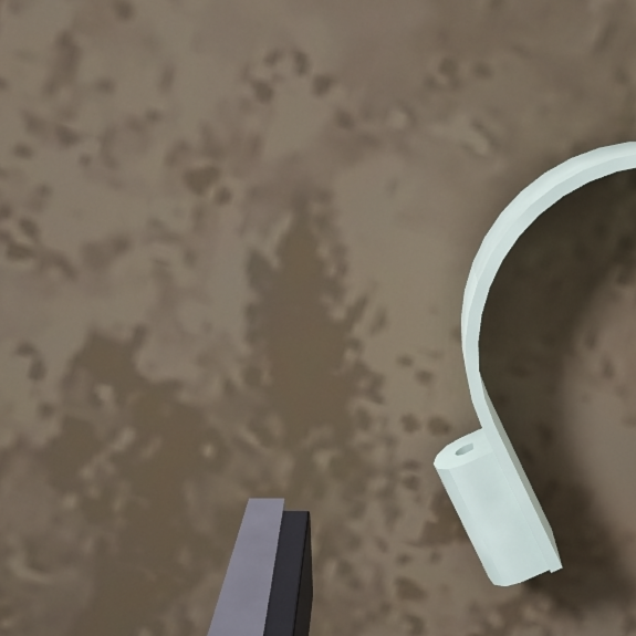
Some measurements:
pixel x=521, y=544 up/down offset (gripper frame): down by 0.101 m
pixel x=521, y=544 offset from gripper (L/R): right by 0.016 m
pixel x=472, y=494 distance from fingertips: 0.172 m
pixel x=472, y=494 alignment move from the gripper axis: right by 0.004 m, then down by 0.089 m
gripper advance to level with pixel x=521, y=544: 0.144 m
